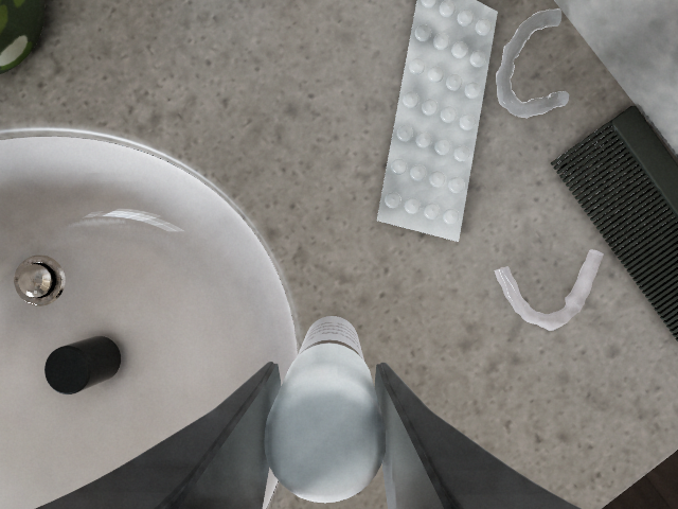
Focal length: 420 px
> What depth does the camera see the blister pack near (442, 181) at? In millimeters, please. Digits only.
253
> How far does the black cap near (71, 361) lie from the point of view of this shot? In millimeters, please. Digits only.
356
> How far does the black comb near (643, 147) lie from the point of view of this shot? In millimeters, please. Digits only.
254
